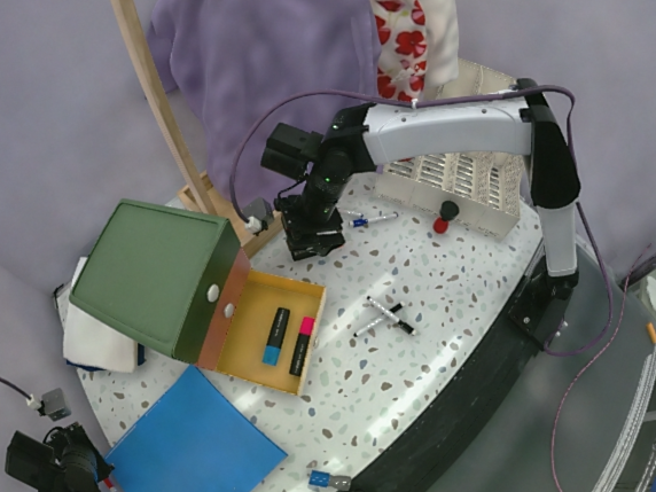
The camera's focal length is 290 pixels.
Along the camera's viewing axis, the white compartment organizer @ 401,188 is 60 centimeters out.
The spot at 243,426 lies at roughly 40 centimeters from the camera.
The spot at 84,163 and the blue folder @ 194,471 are 61 centimeters apart.
